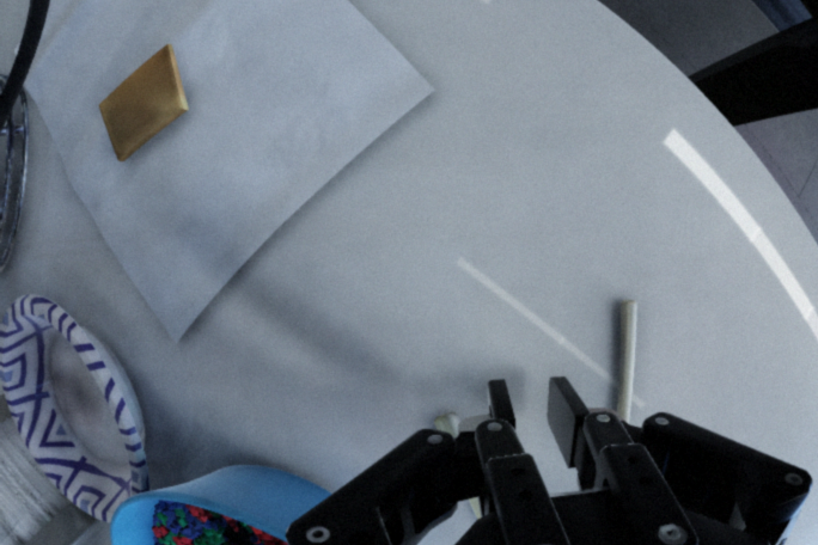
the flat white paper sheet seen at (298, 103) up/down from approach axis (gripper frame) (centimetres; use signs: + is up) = +13
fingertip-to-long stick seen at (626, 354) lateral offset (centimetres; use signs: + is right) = +5
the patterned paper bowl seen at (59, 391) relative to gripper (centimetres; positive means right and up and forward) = [-31, -2, +1]
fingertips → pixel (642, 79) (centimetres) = 15
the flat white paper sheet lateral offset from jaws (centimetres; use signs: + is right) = -10
